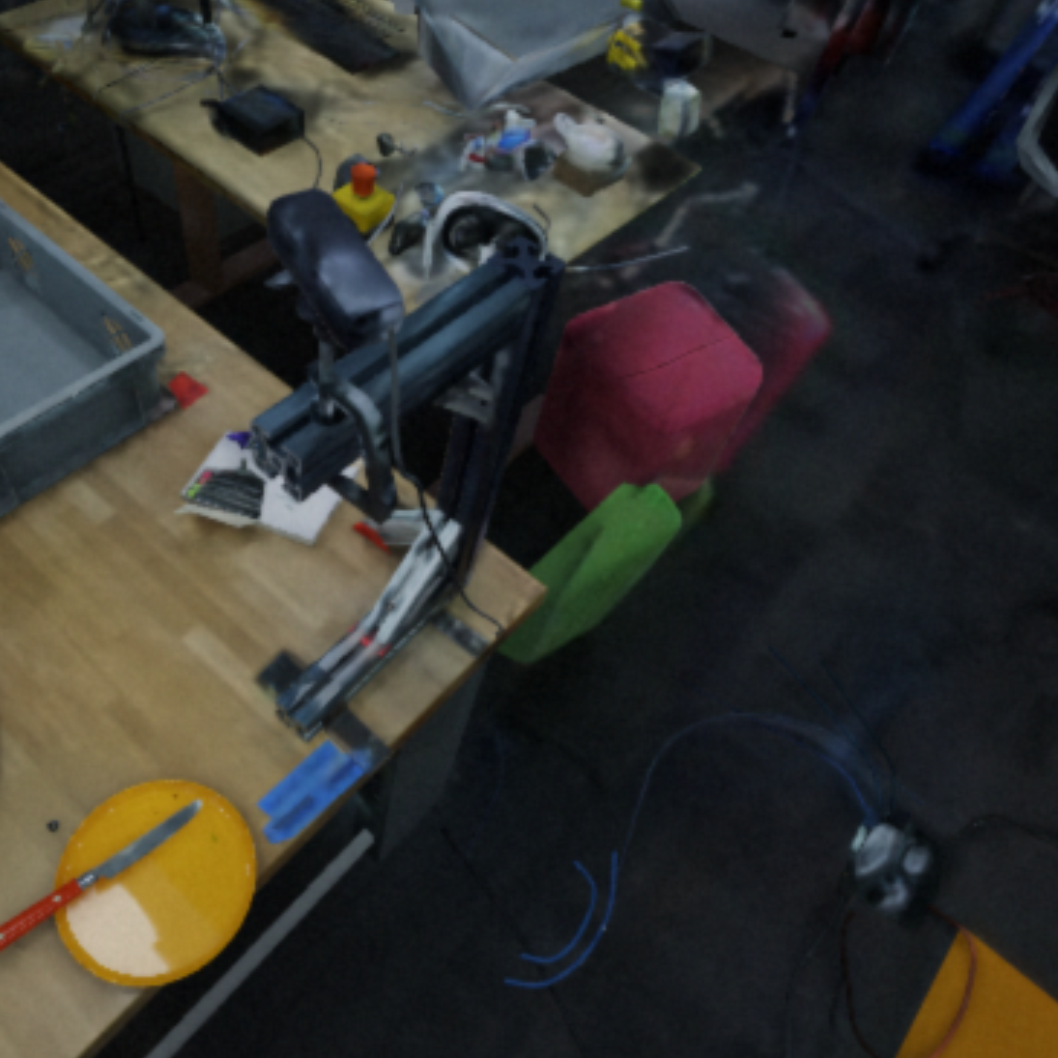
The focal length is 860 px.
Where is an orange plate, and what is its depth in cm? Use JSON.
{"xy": [128, 914], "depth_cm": 76.2}
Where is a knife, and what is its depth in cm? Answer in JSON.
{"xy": [10, 934], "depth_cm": 72.7}
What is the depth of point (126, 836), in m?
0.799
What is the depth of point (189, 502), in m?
1.024
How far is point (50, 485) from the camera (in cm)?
101.2
